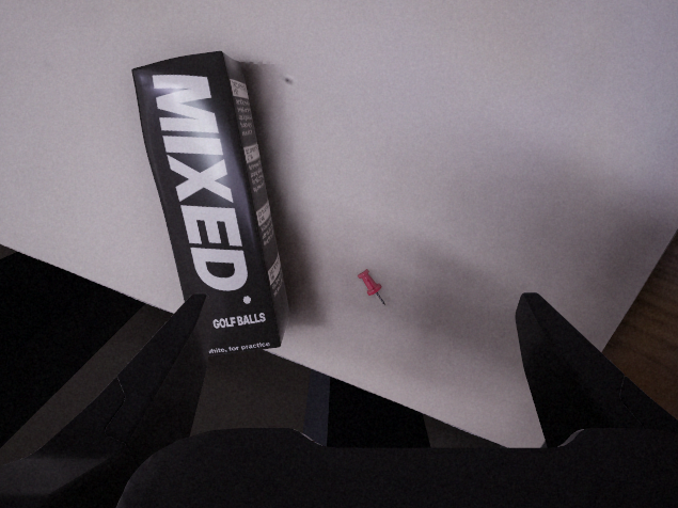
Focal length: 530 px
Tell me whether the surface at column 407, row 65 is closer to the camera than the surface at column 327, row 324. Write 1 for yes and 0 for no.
1
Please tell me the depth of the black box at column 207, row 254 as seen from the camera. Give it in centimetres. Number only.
24.1
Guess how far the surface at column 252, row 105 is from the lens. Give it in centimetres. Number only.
26.1
